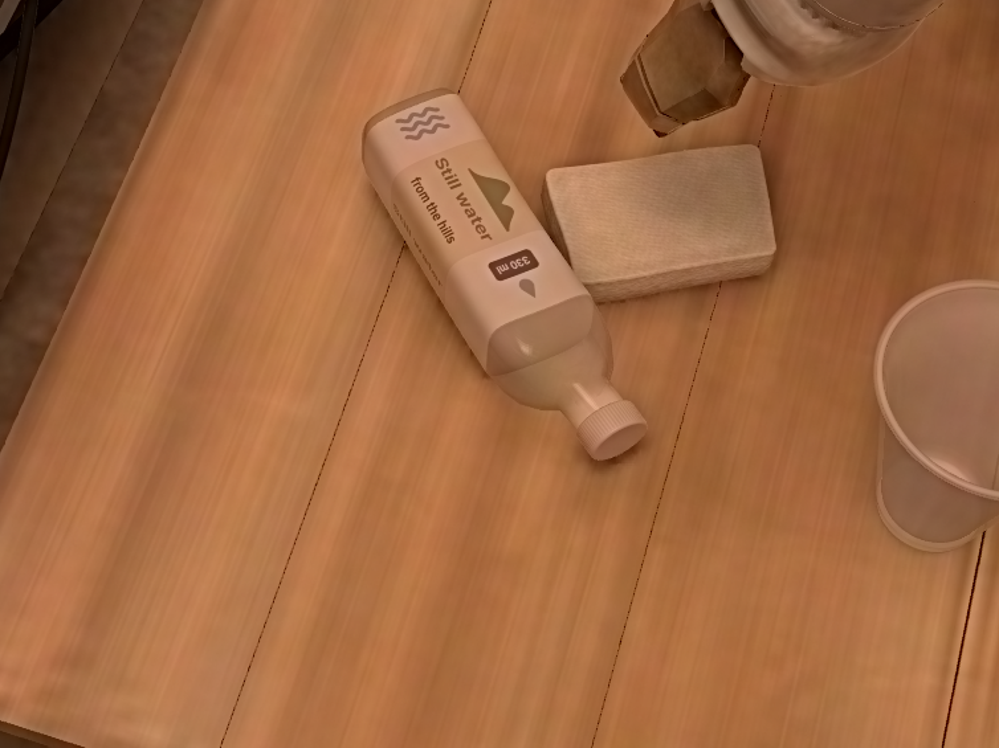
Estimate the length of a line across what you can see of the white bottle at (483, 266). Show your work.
Physical size ≈ 6.2 cm
Endpoints: (438, 296), (543, 228)
Size in the image = √((543 - 438)² + (296 - 228)²) = 125 px
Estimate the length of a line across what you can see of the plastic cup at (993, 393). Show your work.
Physical size ≈ 11.1 cm
Endpoints: (993, 279), (993, 525)
Size in the image = 525 - 279 = 246 px
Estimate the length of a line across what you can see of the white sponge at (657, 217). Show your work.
Physical size ≈ 7.4 cm
Endpoints: (649, 156), (668, 291)
Size in the image = √((668 - 649)² + (291 - 156)²) = 136 px
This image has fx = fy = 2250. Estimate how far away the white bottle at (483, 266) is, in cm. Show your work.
Depth = focal length · physical size / size in the image = 2250 · 6.2 / 125 = 111.6 cm
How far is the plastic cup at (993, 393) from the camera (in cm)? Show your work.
Depth = focal length · physical size / size in the image = 2250 · 11.1 / 246 = 101.5 cm
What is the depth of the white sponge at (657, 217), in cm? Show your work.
Depth = focal length · physical size / size in the image = 2250 · 7.4 / 136 = 122.4 cm
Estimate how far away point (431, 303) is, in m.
1.132
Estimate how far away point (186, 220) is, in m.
1.149
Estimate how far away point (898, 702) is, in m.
1.030
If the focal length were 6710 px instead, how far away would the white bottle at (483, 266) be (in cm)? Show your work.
Depth = focal length · physical size / size in the image = 6710 · 6.2 / 125 = 332.8 cm
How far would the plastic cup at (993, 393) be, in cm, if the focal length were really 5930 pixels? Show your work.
Depth = focal length · physical size / size in the image = 5930 · 11.1 / 246 = 267.6 cm
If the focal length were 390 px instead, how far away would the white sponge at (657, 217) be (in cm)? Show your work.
Depth = focal length · physical size / size in the image = 390 · 7.4 / 136 = 21.2 cm
